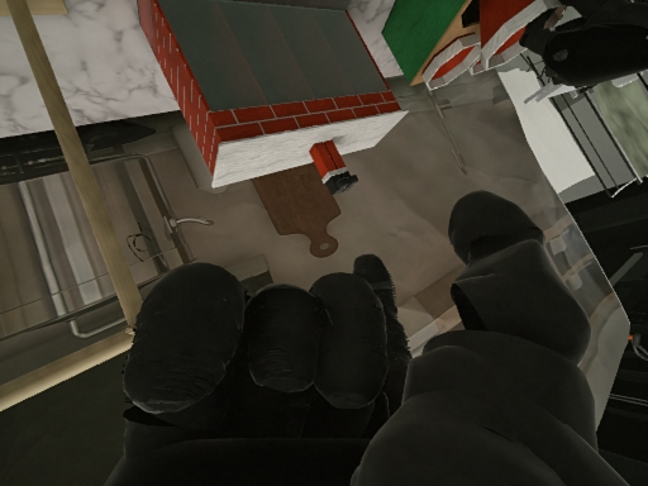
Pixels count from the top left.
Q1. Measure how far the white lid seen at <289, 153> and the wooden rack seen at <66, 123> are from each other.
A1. 207 millimeters

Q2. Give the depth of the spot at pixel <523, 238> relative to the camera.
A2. 74 millimeters

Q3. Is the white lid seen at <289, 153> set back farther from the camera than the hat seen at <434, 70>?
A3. no

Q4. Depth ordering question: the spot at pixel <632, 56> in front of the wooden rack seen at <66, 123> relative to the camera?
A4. no

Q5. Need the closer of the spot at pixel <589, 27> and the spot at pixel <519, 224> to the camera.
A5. the spot at pixel <519, 224>

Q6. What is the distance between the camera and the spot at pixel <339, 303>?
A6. 69 millimeters

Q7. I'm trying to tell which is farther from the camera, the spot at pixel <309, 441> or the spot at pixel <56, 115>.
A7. the spot at pixel <56, 115>

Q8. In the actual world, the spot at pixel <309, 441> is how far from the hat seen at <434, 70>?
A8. 604 millimeters

